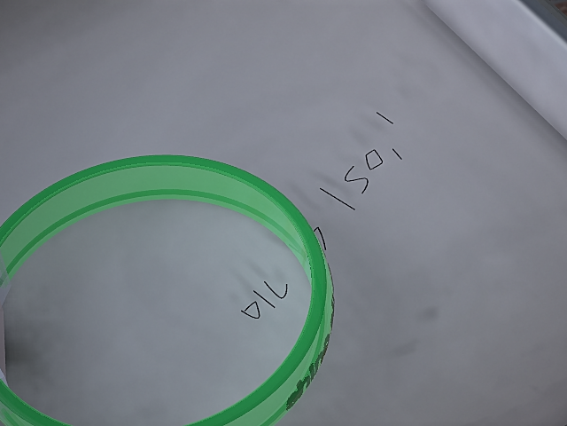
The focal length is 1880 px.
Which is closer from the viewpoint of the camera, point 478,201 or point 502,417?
point 502,417

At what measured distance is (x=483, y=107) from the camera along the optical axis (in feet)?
1.467

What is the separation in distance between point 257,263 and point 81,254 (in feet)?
0.133

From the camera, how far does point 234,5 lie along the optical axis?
1.561 ft

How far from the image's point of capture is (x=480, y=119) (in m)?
0.445

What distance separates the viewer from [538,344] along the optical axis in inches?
15.86

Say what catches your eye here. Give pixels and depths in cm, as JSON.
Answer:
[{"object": "green bangle", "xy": [232, 185], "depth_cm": 42.4}]

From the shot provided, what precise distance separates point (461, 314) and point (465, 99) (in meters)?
0.063

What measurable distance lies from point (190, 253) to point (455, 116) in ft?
0.237

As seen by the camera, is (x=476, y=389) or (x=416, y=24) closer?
(x=476, y=389)

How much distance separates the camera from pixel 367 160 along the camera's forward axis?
0.440 meters

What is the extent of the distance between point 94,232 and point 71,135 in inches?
1.24

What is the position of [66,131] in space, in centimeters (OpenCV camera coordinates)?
(-5.2, -1.9, 45.3)

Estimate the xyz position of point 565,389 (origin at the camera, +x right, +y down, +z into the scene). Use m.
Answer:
(0.059, 0.037, 0.395)

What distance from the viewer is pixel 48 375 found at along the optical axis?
0.408m

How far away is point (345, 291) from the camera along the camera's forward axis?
0.416 metres

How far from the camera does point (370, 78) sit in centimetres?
45.6

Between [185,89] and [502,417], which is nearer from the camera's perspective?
[502,417]
